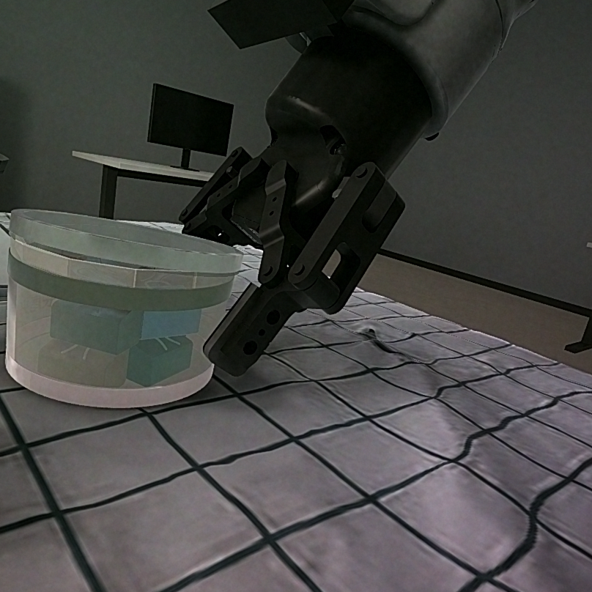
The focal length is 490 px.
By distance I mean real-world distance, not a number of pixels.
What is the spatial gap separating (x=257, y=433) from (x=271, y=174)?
0.120 meters

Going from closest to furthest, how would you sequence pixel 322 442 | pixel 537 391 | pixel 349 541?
pixel 349 541 < pixel 322 442 < pixel 537 391

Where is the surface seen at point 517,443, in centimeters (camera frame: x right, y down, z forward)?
(10.4, 7.0, 23.7)

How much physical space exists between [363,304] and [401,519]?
0.297 metres

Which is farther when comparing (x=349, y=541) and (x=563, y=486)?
(x=563, y=486)

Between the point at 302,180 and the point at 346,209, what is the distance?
4.4cm

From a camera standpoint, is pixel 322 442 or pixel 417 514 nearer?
pixel 417 514

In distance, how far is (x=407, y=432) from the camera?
227 millimetres

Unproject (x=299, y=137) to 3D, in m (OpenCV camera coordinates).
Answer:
(0.001, -0.080, 0.248)

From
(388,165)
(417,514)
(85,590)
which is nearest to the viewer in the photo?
(85,590)

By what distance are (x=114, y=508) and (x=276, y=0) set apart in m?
0.201

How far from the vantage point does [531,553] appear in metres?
0.159

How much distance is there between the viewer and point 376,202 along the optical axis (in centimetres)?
19.8

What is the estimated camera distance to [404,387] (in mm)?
279

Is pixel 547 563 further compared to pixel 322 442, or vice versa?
pixel 322 442

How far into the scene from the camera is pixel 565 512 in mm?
189

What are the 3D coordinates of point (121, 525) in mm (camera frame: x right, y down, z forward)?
(-49, 65, 134)

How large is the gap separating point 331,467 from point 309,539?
1.67 inches

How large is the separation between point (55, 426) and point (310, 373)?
0.137m

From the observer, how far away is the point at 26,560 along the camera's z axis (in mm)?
117

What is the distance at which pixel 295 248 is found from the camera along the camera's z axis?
0.218 meters

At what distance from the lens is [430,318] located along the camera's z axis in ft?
1.473

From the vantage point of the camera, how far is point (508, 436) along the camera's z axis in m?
0.243
